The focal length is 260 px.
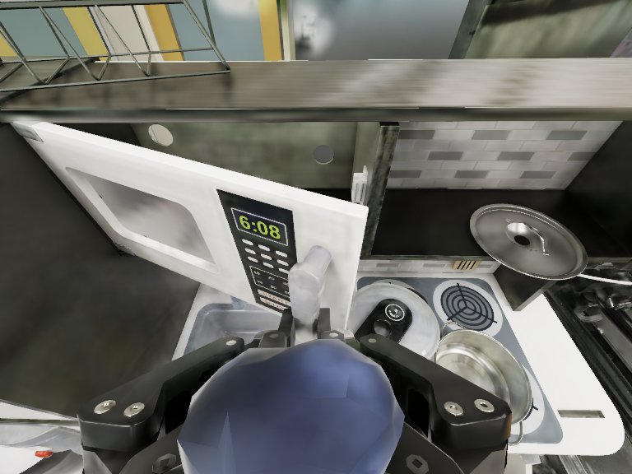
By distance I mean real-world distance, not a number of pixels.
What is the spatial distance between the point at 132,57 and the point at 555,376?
0.655 meters

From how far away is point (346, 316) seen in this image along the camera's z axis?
0.193 m

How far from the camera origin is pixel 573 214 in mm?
341

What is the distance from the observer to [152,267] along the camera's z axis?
368 mm

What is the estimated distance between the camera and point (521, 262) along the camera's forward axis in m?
0.285

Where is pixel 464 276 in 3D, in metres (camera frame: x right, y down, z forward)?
(0.299, 0.079, 0.526)

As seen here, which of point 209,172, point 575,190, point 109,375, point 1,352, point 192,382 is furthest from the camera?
point 575,190

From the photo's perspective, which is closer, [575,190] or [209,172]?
[209,172]

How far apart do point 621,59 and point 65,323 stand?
0.582 metres

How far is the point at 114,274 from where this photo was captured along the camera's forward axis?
0.300m

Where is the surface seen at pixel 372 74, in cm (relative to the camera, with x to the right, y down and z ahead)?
(4.9, -14.3, 22.9)

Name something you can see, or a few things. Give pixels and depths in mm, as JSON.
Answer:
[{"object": "wire basket", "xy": [68, 4], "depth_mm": 200}, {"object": "round silver metal disc", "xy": [493, 233], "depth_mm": 312}]

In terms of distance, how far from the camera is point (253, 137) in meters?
0.329

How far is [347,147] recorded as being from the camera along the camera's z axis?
0.336 m

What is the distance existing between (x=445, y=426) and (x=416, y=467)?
0.018 m

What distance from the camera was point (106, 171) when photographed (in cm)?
18.9

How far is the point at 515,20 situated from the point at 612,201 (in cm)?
28.7

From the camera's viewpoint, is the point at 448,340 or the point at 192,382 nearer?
the point at 192,382
